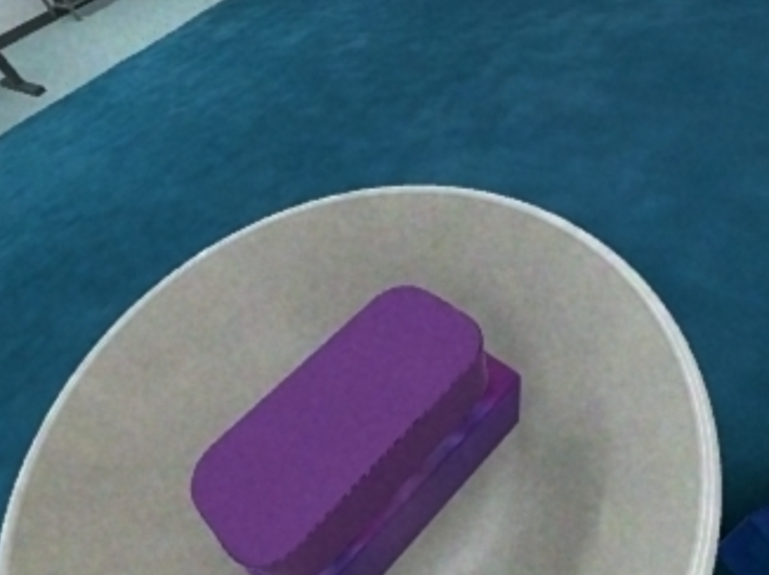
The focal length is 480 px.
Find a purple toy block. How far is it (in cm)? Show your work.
Position in the image: (333, 448)
Edges: (243, 567), (481, 329)
Span in the image = √((481 − 243)² + (567 − 329)²) = 337 px
Physical span ≈ 5.4 cm
Distance from the camera = focal length × physical span ÷ span in the image = 480 × 5.4 ÷ 337 = 7.7 cm
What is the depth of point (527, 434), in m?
0.111
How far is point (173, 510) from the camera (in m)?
0.108
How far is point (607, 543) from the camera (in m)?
0.079
